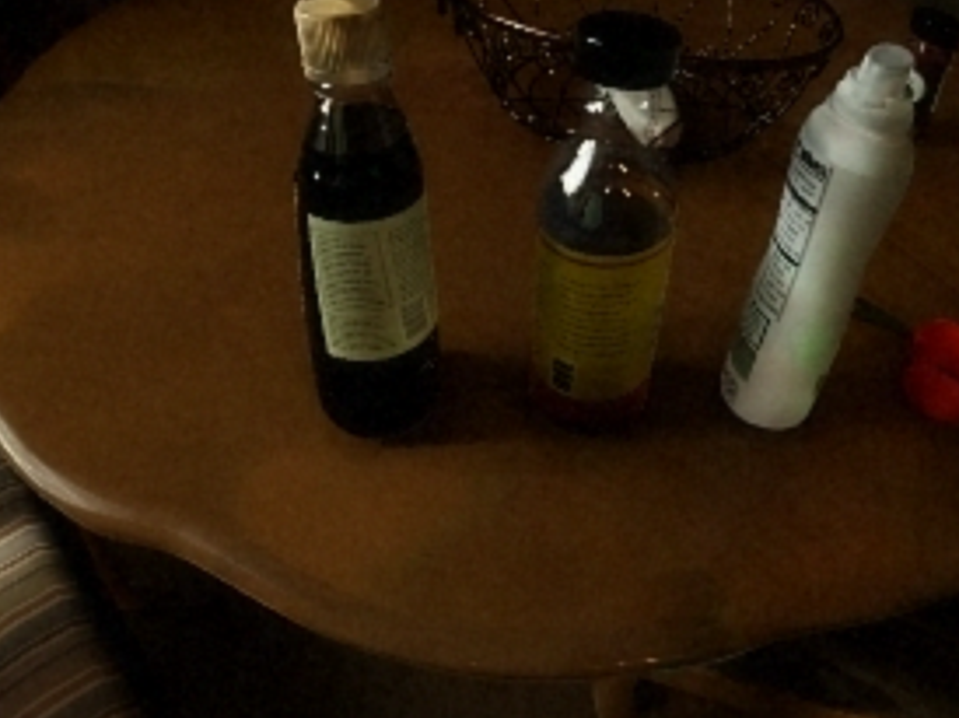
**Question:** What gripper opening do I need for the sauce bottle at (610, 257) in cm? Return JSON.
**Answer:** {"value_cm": 5.8}

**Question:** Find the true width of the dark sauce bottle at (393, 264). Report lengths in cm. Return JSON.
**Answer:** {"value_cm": 5.6}

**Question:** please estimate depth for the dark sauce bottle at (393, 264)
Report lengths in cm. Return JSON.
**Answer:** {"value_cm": 31.6}

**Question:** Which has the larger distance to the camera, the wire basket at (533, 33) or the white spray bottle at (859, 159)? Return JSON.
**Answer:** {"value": "wire basket"}

